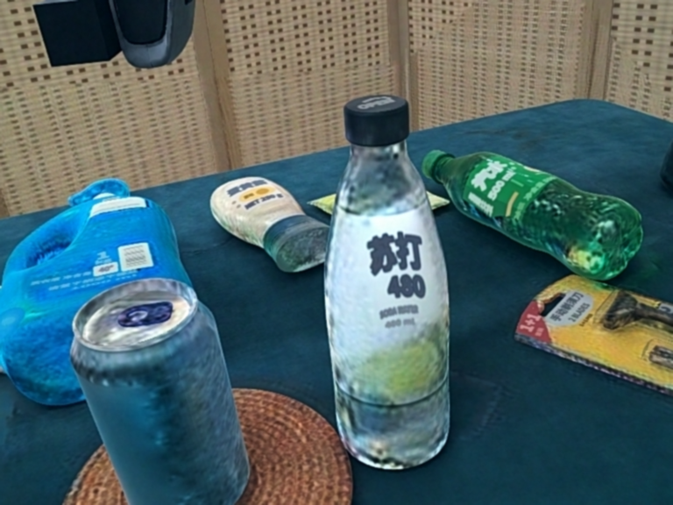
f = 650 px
Q1. Depth to the drink can at (x=147, y=374), please.
[a] 10.7 inches
[b] 22.9 inches
[c] 2.3 inches
[d] 5.0 inches
A1. a

Q2. Between the cream squeeze bottle at (x=300, y=238) and the drink can at (x=147, y=374), how far is it?
[a] 3.4 inches
[b] 1.9 inches
[c] 6.1 inches
[d] 11.0 inches
A2. d

Q3. Which of these two is further from the camera: the cream squeeze bottle at (x=300, y=238), the yellow razor package at (x=592, y=318)?
[a] the cream squeeze bottle
[b] the yellow razor package
A3. a

